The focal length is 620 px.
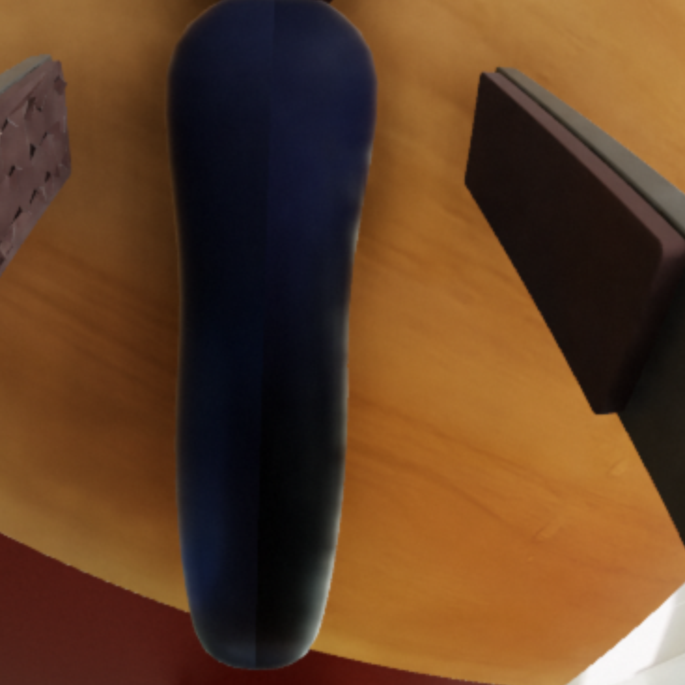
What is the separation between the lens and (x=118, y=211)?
0.114 m

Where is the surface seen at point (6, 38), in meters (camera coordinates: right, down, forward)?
(-0.063, -0.055, 0.095)

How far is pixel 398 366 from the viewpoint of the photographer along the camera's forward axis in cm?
13.6

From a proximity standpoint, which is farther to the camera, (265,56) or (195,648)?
(195,648)

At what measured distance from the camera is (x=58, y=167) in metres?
0.084

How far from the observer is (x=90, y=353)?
0.128m

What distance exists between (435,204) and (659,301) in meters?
0.074

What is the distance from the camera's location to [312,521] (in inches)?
4.24

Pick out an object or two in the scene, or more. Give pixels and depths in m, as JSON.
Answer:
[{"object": "chisel", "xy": [262, 271], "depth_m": 0.088}]

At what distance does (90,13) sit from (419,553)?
0.153 metres

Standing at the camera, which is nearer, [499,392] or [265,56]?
[265,56]

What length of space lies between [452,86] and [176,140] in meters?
0.055

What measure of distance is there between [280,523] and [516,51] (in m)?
0.096

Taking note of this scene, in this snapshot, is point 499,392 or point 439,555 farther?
point 439,555

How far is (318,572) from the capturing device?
115mm

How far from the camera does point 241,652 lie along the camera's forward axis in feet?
0.395

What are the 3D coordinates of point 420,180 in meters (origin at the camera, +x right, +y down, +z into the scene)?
(0.015, -0.031, 0.117)

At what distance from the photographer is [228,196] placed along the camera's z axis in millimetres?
83
